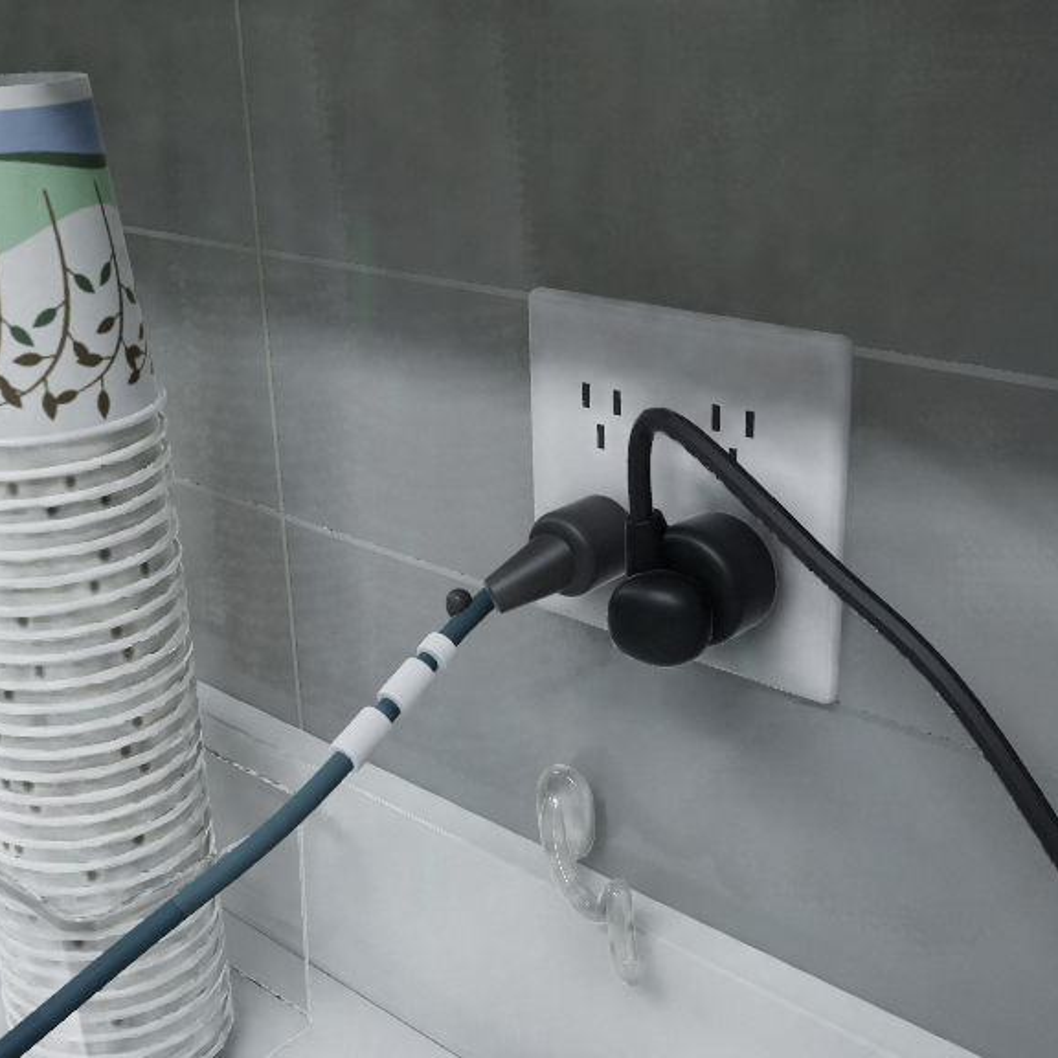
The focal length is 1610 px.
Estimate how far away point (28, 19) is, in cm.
68.7
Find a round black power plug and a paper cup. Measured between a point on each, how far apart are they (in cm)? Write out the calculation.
Round black power plug: at (693, 583), depth: about 46.2 cm
Paper cup: at (65, 300), depth: about 52.6 cm
Offset across the image: about 21.3 cm
Depth offset = 52.6 - 46.2 = 6.4 cm
Total distance = sqrt(offset across the image^2 + depth offset^2) = sqrt(21.3^2 + 6.4^2) = 22.2 cm
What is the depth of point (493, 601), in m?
0.504
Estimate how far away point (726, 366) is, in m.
0.465
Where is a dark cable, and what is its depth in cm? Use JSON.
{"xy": [250, 849], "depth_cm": 45.1}
